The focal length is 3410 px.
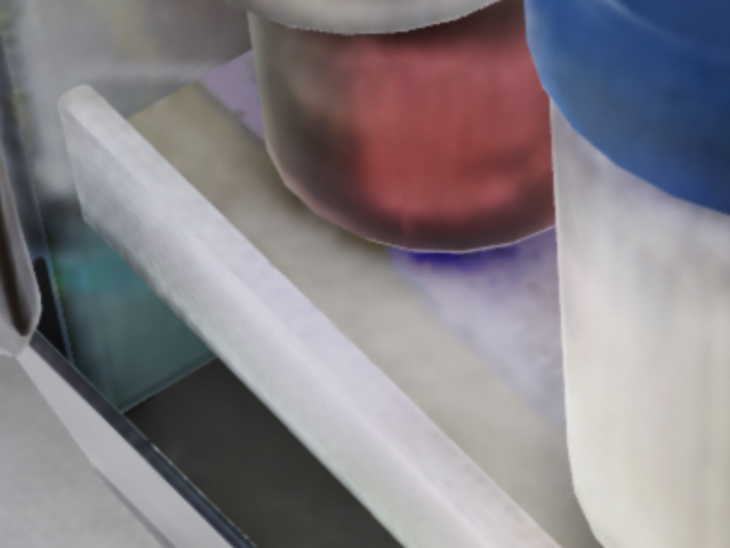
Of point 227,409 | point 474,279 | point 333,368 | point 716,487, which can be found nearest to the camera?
point 716,487

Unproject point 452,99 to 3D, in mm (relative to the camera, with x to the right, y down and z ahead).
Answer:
(12, -24, 473)

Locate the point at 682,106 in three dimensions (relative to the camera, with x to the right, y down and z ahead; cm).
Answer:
(3.5, -1.8, 37.5)

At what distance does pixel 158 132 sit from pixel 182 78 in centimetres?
1.1

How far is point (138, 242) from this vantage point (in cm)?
50.8

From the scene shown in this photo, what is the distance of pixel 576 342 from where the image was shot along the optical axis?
1.428 ft

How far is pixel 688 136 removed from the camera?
1.240 feet

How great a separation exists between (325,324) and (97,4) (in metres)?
0.068

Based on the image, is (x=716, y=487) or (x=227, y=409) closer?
(x=716, y=487)

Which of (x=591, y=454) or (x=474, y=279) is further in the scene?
(x=474, y=279)

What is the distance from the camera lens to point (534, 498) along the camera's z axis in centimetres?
47.0

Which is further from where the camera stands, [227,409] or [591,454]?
[227,409]

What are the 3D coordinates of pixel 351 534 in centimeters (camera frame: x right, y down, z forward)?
(-0.2, 4.2, 55.2)

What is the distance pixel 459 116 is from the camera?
0.476 m

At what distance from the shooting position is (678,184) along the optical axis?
38.4 centimetres

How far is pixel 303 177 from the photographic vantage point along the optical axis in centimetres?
50.0

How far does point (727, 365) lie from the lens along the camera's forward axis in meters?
0.407

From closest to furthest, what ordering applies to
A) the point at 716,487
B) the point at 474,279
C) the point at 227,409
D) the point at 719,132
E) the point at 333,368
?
the point at 719,132 → the point at 716,487 → the point at 333,368 → the point at 474,279 → the point at 227,409

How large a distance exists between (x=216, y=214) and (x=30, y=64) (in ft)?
0.133

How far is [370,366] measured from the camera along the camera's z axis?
467 millimetres

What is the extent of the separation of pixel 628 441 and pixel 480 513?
26mm

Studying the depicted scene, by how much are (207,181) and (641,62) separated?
5.91 inches

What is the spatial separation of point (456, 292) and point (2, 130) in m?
0.076
